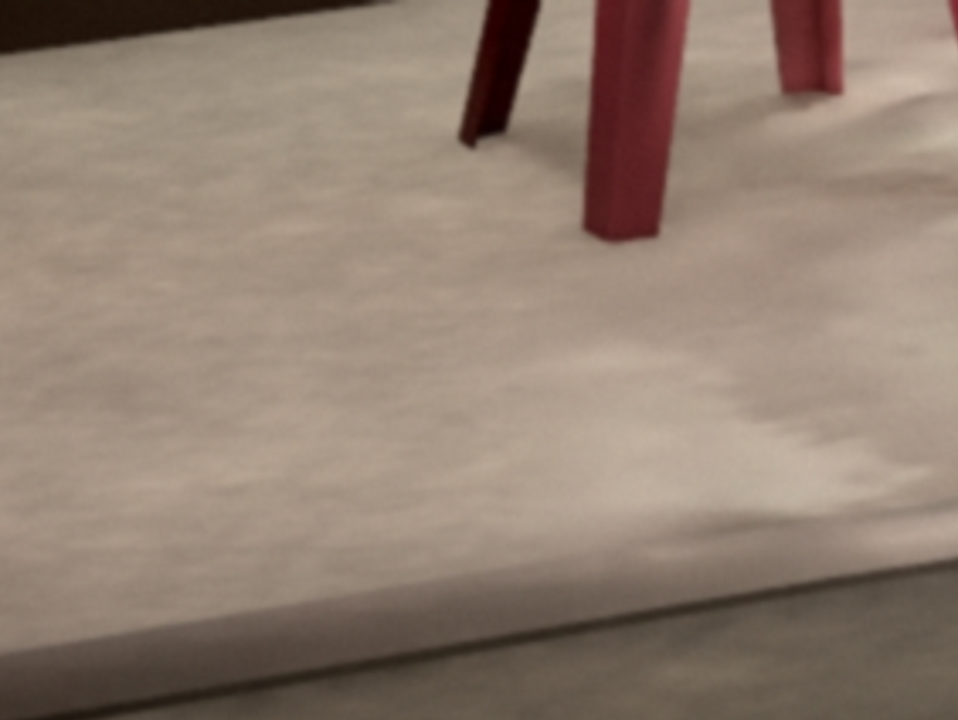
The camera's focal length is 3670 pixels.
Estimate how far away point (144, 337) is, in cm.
281.2
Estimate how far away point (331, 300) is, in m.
2.875
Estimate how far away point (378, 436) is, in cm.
257.7
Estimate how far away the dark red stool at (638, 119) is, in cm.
305.8
